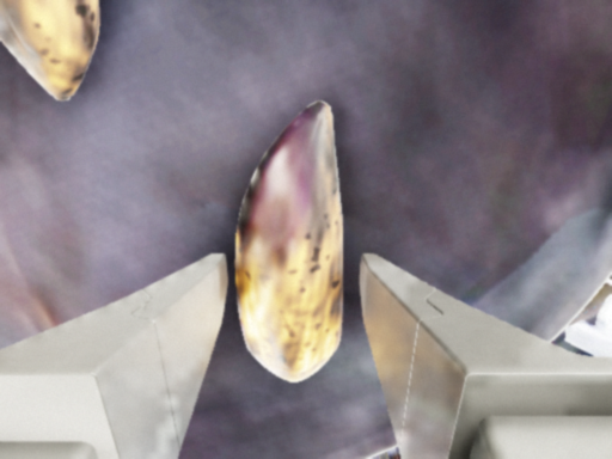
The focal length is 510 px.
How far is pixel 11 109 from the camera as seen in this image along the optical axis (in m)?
0.13

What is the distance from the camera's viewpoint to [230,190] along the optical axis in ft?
0.48

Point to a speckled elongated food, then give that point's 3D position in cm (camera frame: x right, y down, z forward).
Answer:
[285, 216], at (-0.5, -0.3, 12.4)

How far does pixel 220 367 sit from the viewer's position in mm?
182

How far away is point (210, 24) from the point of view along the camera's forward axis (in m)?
0.12

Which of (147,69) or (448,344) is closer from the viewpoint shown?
(448,344)

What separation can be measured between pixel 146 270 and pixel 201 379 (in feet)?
0.16

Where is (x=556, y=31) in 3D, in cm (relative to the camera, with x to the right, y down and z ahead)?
(6.3, -5.0, 12.7)

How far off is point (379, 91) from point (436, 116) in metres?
0.02

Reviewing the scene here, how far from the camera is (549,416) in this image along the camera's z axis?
0.254 ft

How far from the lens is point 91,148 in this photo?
139 millimetres

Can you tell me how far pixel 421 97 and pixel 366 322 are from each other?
0.202ft

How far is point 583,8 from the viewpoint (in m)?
0.12

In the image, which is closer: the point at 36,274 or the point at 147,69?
the point at 147,69

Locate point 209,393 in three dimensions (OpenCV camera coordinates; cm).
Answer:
(-3.6, 6.1, 18.8)

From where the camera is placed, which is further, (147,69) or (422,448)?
(147,69)

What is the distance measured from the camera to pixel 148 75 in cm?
13.0

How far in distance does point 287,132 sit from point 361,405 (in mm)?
109
